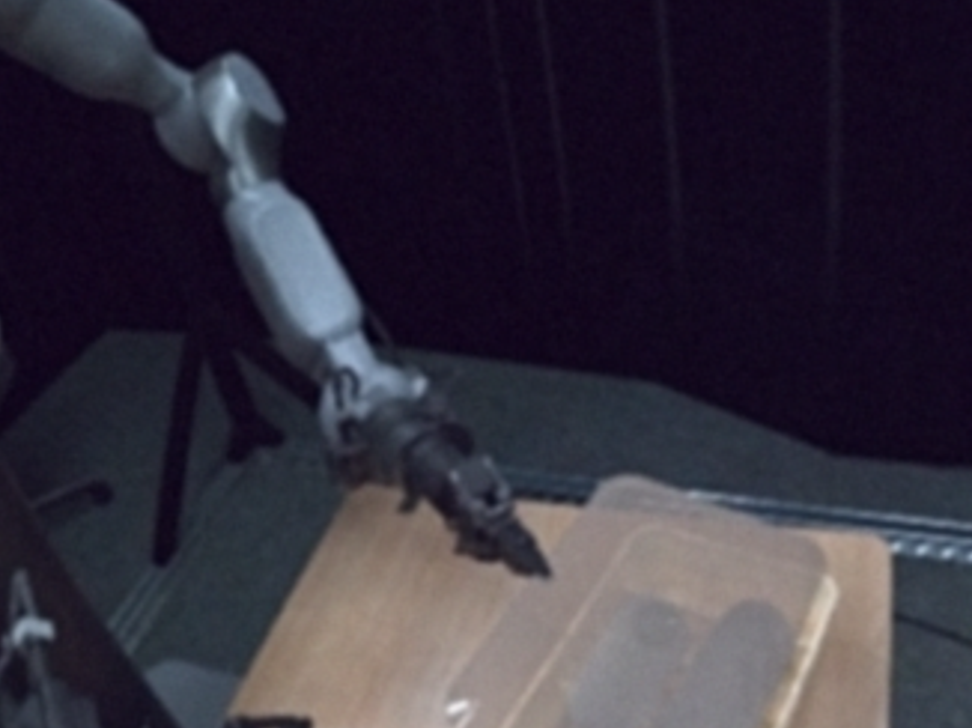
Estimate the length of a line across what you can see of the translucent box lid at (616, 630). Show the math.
True span ≈ 19.6 cm
Edges: (522, 590), (774, 698)
Apparent span = √((774 - 522)² + (698 - 590)²) = 274 px
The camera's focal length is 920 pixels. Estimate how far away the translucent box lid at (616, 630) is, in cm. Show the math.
Distance from the camera = focal length × true span / apparent span = 920 × 19.6 / 274 = 65.8 cm
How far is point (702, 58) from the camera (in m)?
1.58
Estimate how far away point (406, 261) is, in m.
2.18
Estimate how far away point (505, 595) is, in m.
0.89
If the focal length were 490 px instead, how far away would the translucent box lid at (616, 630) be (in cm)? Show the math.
Distance from the camera = focal length × true span / apparent span = 490 × 19.6 / 274 = 35.1 cm
